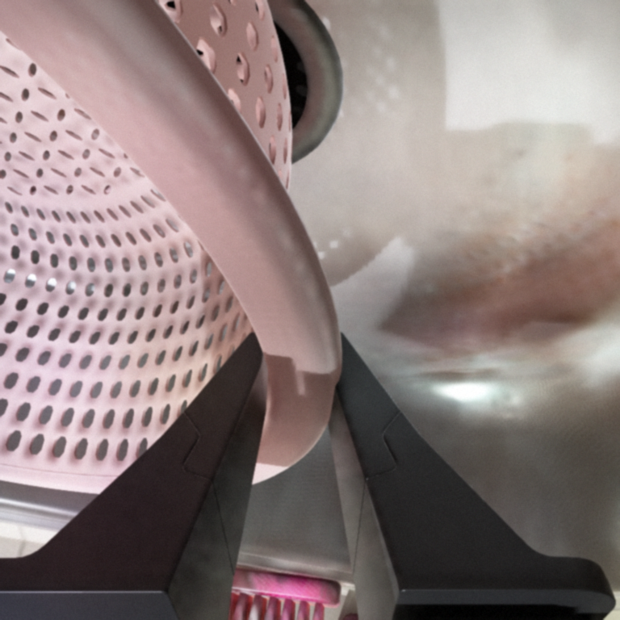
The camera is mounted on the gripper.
Camera-to-pink plastic colander at pixel (246, 236) range? [cm] No need to be exact. Just the number.
=> 8
Estimate the camera's range to the spot at (197, 57). [cm] No need to be exact. Just the number.
=> 6
I'd like the distance from the camera to the spot at (479, 55). [cm] No need to be exact. Just the number.
=> 19
